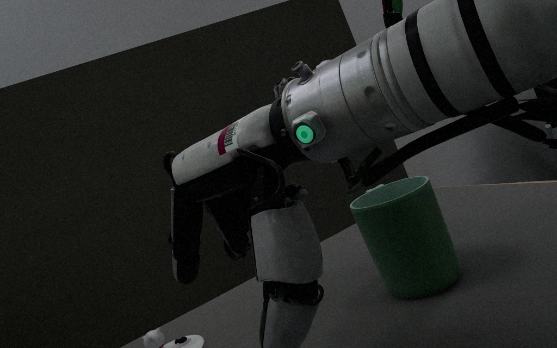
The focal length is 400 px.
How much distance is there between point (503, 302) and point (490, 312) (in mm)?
16

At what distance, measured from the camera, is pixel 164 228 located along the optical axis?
2.718 feet

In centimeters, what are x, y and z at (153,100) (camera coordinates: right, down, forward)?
(-26.4, -15.5, 83.6)

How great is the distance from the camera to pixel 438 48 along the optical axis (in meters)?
0.175

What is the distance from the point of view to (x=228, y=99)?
882 millimetres

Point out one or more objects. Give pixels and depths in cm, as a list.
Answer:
- green cup (420, 249): 37.6 cm

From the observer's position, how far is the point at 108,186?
801 mm

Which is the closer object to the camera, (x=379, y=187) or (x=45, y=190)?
(x=379, y=187)

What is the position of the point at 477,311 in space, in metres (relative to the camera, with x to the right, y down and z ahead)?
(0.167, 0.115, 0.331)

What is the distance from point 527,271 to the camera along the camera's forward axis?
35.8 cm

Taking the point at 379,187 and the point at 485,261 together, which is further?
the point at 379,187

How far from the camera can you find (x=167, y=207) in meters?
0.832

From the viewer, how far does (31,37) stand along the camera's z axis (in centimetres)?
136.8

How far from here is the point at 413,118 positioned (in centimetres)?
19.8

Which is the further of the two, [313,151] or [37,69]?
[37,69]

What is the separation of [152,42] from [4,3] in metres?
0.893

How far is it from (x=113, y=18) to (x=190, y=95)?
0.825 metres

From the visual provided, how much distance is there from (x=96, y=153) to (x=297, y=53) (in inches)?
19.71
